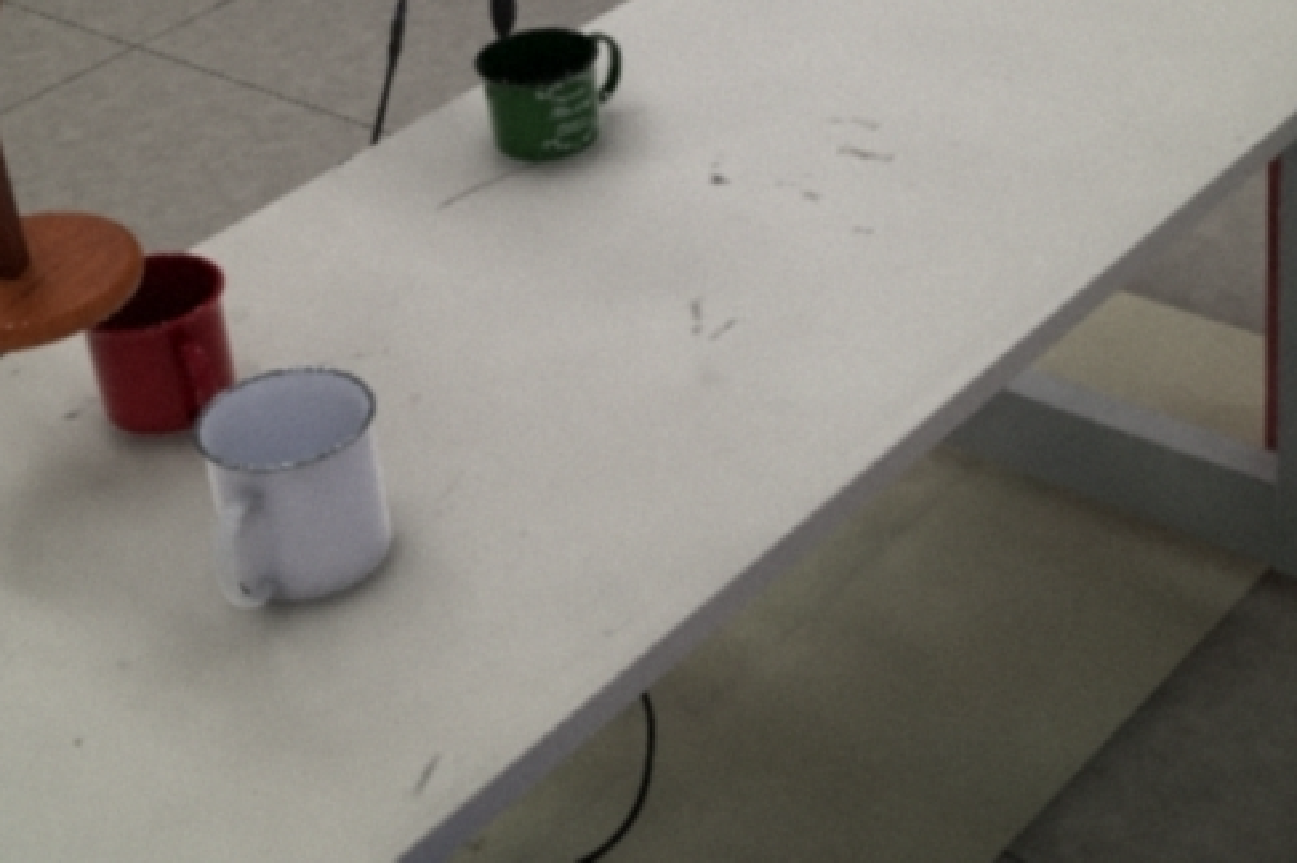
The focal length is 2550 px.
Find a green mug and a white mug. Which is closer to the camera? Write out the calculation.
Green mug: pixel (544, 118), depth: about 196.2 cm
White mug: pixel (310, 520), depth: about 149.2 cm
Compare the depths: 149.2 < 196.2
Closer: white mug
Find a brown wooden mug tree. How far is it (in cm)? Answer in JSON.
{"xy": [70, 283], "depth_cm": 157.6}
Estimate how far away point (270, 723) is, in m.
1.423
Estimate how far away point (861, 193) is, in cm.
190.0
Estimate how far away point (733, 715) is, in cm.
224.7
